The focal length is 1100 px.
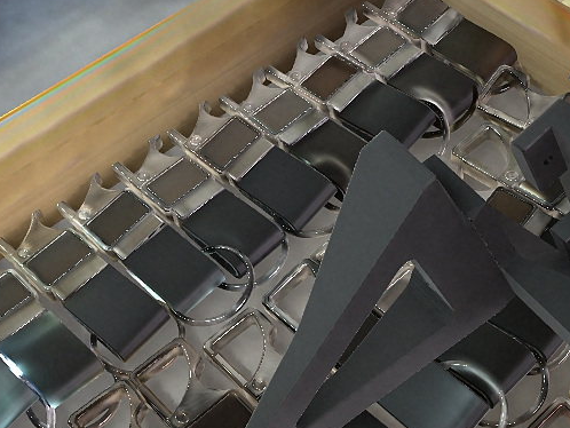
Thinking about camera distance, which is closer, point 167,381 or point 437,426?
point 437,426

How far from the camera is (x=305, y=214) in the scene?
0.373 meters

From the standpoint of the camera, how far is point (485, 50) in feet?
1.374

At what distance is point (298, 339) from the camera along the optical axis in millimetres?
234

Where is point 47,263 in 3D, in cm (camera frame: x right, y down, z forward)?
(-7.9, 1.7, 36.9)

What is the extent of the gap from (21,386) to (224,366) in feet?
0.202

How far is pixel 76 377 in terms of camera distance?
0.339 meters

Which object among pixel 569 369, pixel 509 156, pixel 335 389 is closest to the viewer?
pixel 335 389

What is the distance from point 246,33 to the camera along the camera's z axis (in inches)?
16.02

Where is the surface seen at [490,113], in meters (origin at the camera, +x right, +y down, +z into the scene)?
(0.075, -0.036, 0.399)

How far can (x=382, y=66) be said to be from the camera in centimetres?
41.6

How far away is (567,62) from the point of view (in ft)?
1.303

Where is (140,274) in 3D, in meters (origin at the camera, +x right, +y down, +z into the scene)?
(-0.048, 0.020, 0.365)

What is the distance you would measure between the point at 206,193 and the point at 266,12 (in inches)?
3.02

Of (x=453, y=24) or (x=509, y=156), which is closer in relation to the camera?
(x=509, y=156)

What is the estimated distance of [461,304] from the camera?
0.850 ft

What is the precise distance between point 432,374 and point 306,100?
0.126 meters

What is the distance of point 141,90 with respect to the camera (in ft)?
1.277

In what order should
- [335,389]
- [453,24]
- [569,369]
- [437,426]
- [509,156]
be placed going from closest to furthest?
[335,389]
[437,426]
[569,369]
[509,156]
[453,24]

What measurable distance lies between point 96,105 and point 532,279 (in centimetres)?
18.9

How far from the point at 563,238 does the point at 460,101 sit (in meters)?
0.153

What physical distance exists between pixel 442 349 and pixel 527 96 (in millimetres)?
161

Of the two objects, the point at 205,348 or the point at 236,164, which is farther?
the point at 236,164
